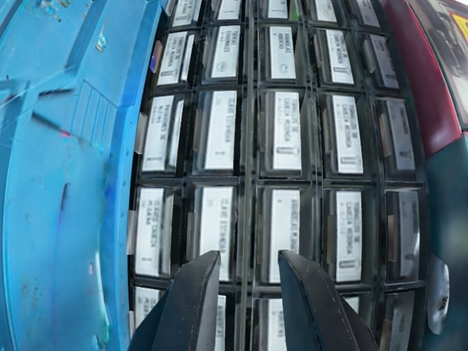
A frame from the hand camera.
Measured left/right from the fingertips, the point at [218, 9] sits 19 mm to the left.
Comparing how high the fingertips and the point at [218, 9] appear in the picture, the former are lower.
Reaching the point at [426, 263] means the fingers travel 95 mm to the right, 22 mm down and 12 mm forward.
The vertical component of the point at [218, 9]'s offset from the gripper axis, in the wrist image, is 113 mm up.
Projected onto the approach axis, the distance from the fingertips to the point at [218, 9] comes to 113 mm.
